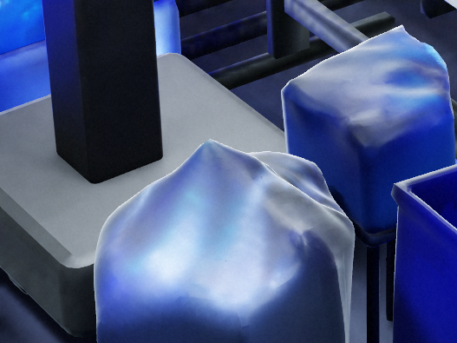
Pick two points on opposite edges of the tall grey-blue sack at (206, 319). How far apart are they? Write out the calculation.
Actual size ≈ 39.5 cm
Edge pixels: (96, 319), (350, 319)
Apparent size = 350 - 96 = 254 px
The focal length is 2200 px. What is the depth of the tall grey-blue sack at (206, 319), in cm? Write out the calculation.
Depth = focal length · actual size / apparent size = 2200 · 39.5 / 254 = 342.1 cm
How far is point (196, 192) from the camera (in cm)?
342.8
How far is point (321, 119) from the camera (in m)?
3.72
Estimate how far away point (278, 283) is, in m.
3.30
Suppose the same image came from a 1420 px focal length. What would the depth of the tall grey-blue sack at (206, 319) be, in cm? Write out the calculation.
Depth = focal length · actual size / apparent size = 1420 · 39.5 / 254 = 220.8 cm
